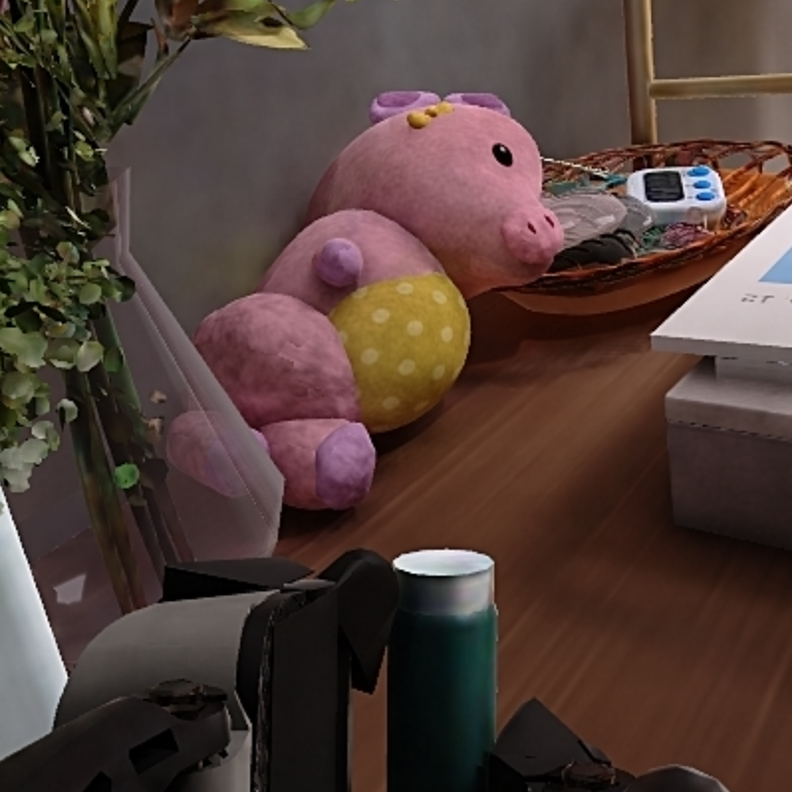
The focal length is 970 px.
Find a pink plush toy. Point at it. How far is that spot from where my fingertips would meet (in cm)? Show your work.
Where the fingertips would meet: at (442, 763), depth ≈ 14.1 cm
Pink plush toy: at (324, 322), depth ≈ 38.6 cm
Forward = object depth − fingertip depth = 38.6 − 14.1 = 24.5 cm
Right of the fingertips ≈ -6.2 cm
Down from the fingertips ≈ -7.0 cm
Total distance = √(forward² + right² + down²) = √(24.5² + (-6.2)² + (-7.0)²) = 26.2 cm
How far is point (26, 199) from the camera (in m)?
0.24
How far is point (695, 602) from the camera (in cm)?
30.1
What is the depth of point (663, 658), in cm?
28.0
